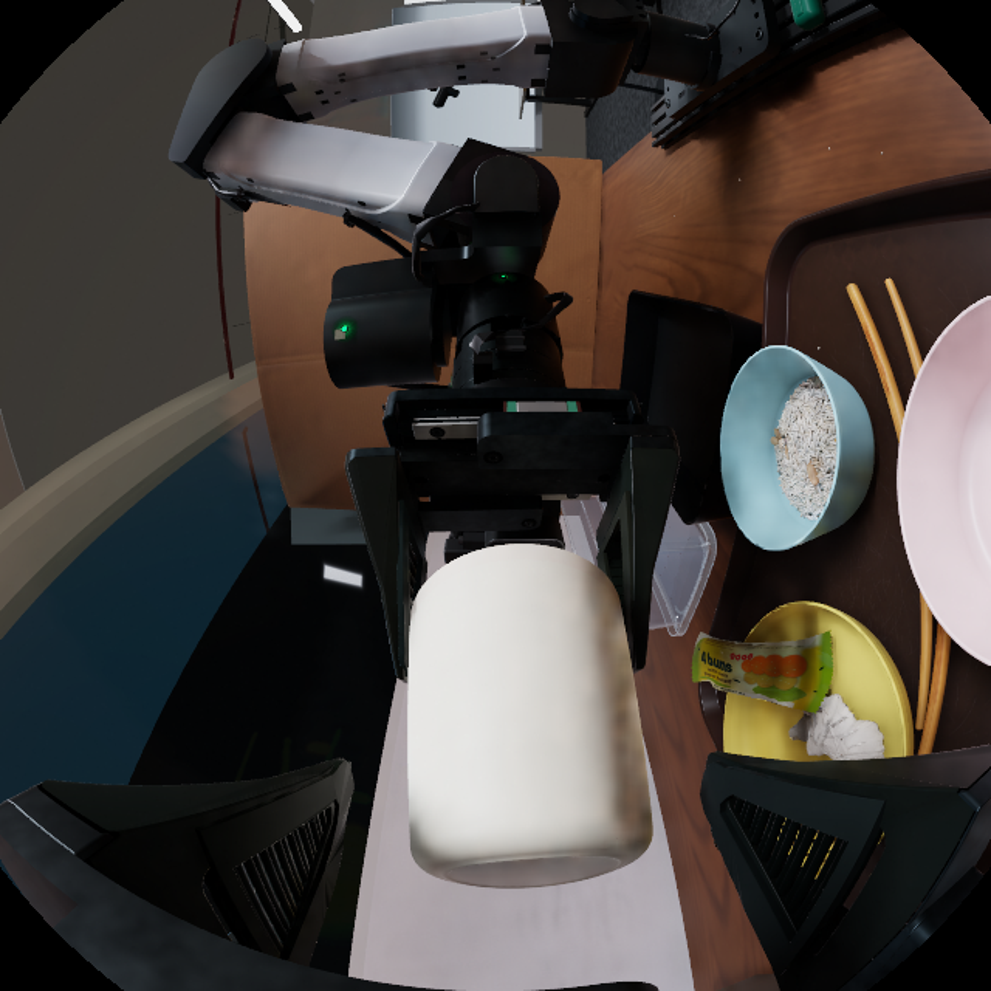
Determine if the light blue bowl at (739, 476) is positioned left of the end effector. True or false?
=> False.
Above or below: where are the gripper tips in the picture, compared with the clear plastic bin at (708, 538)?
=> Below.
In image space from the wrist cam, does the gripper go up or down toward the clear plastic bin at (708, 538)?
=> Up.
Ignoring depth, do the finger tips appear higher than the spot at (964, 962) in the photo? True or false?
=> True.
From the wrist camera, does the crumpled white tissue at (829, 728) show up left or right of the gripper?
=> Right.
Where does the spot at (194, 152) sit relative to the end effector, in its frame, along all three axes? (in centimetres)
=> 20.6 cm left, then 30.0 cm up, then 7.1 cm forward.
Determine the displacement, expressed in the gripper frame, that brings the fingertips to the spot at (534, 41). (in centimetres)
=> 1.9 cm right, then 38.1 cm up, then 7.3 cm forward.
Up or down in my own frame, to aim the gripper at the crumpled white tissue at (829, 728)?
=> Down.
